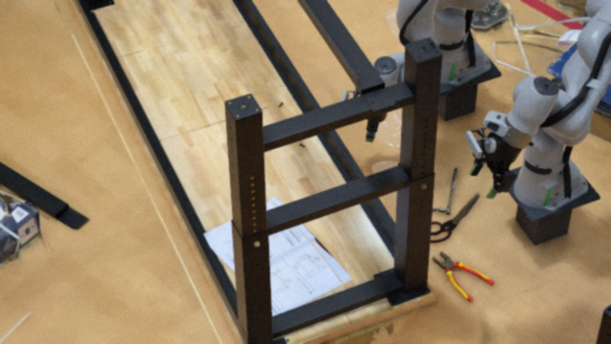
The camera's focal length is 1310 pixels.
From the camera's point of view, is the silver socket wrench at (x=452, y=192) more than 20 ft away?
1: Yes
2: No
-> 2: No
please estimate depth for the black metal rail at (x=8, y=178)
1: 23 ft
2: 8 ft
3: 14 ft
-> 3: 14 ft
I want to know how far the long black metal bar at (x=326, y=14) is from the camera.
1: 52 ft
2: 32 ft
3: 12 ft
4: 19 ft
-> 3: 12 ft
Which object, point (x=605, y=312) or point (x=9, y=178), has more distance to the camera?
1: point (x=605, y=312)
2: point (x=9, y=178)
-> 2: point (x=9, y=178)
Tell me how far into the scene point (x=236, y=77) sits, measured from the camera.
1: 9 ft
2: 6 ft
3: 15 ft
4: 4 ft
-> 3: 15 ft
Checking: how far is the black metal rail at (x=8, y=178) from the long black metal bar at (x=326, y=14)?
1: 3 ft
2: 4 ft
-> 2: 4 ft
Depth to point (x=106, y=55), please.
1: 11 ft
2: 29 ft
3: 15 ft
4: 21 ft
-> 3: 15 ft
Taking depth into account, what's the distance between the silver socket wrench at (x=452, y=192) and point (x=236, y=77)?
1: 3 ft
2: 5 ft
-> 1: 3 ft
